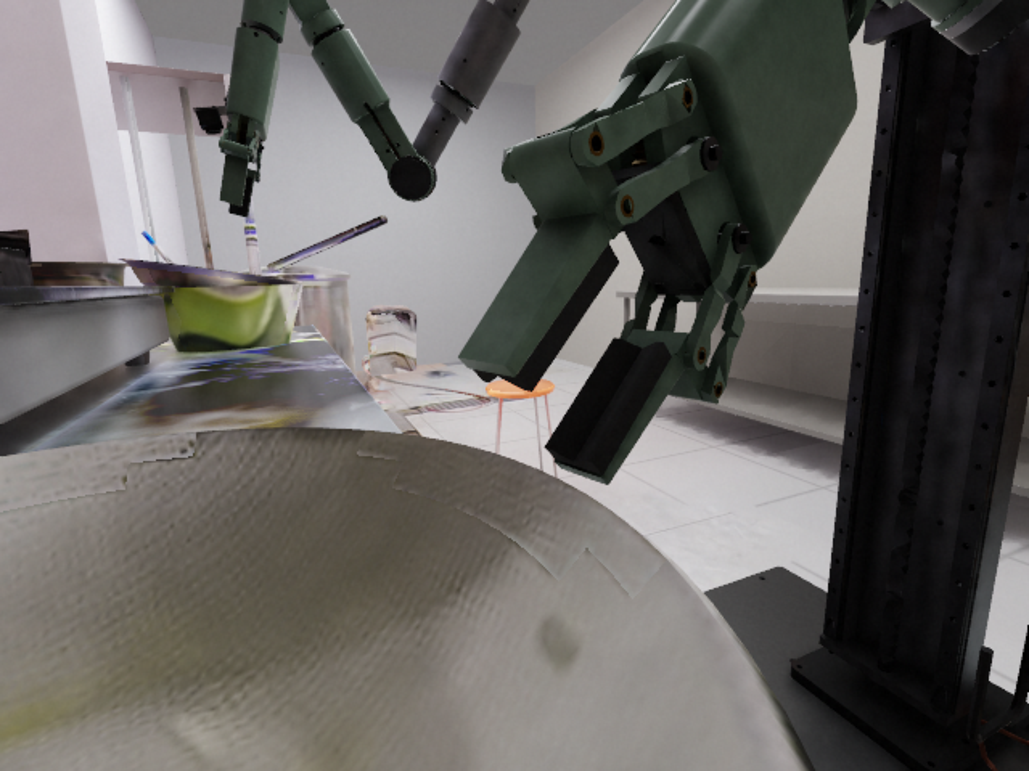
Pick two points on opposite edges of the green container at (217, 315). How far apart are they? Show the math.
True span ≈ 10.5 cm
Opposite edges: (224, 286), (226, 349)
Apparent span = √((226 - 224)² + (349 - 286)²) = 63 px
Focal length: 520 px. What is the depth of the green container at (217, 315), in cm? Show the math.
Depth = focal length × true span / apparent span = 520 × 10.5 / 63 = 86.7 cm
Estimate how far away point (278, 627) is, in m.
0.140
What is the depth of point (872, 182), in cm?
53.9
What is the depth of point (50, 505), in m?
0.161
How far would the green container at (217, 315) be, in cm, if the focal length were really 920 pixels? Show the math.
Depth = focal length × true span / apparent span = 920 × 10.5 / 63 = 153.3 cm
